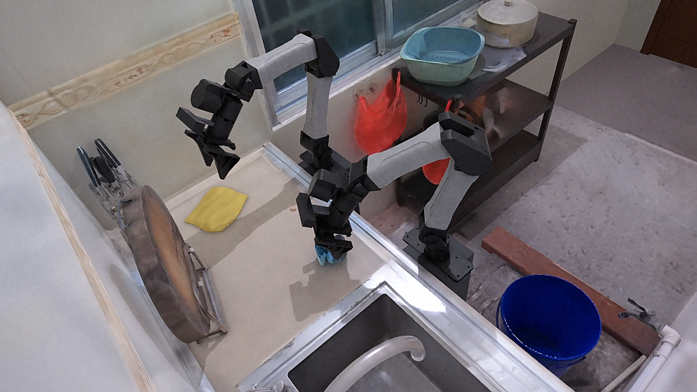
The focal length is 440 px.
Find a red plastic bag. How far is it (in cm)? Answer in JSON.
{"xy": [369, 126], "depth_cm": 177.1}
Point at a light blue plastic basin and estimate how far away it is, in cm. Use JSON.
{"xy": [439, 58], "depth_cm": 182.0}
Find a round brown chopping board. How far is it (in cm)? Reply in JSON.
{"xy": [148, 234], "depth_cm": 83.2}
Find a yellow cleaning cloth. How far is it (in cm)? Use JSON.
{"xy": [224, 209], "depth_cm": 134.6}
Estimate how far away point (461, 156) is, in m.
0.873
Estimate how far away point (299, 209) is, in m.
1.045
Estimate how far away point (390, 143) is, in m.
1.867
